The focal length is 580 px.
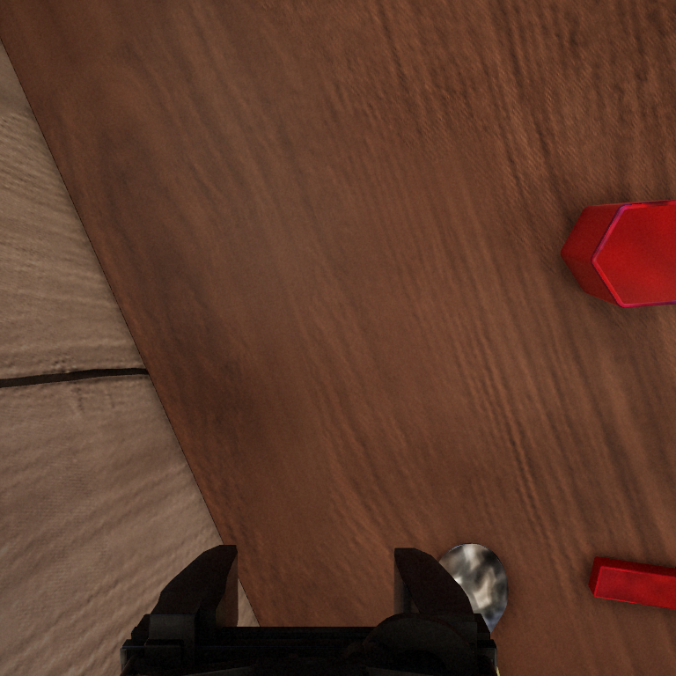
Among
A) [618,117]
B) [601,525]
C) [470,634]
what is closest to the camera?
[470,634]

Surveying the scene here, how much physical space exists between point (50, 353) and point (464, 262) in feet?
0.551

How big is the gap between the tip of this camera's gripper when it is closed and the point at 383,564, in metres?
0.091

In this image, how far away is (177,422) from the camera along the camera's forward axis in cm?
27.6

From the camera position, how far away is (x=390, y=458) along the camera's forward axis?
0.270 meters

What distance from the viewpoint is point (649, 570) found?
263mm

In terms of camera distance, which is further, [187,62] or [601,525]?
[601,525]

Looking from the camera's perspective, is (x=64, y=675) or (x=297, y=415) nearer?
(x=64, y=675)

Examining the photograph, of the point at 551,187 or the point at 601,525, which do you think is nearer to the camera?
the point at 551,187

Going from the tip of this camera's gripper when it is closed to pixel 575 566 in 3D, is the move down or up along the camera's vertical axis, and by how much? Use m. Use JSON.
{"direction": "down", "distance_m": 0.024}

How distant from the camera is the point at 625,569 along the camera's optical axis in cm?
26.2

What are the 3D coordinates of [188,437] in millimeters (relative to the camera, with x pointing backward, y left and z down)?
(-277, 72, 48)

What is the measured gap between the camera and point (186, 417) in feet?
0.902

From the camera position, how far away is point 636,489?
26.2 cm

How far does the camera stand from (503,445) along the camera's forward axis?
264mm

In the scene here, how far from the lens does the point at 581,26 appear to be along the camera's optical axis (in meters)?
0.225

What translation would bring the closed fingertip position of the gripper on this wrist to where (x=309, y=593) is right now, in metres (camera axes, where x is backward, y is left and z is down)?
(-0.089, 0.007, 0.044)

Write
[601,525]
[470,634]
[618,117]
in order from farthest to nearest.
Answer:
[601,525], [618,117], [470,634]

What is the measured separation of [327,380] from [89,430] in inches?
4.03

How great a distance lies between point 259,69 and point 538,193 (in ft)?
0.416

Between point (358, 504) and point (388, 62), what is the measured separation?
0.197 metres

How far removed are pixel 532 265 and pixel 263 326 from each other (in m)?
0.121

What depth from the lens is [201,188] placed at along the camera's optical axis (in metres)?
0.252

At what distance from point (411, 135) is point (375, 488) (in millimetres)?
160

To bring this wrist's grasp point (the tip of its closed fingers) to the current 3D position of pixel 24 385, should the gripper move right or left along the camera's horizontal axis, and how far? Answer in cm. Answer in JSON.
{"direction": "left", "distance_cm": 9.8}

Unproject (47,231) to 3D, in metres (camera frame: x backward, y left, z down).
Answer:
(-0.233, 0.118, -0.043)

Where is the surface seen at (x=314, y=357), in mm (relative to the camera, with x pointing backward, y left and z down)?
(-263, 11, 9)
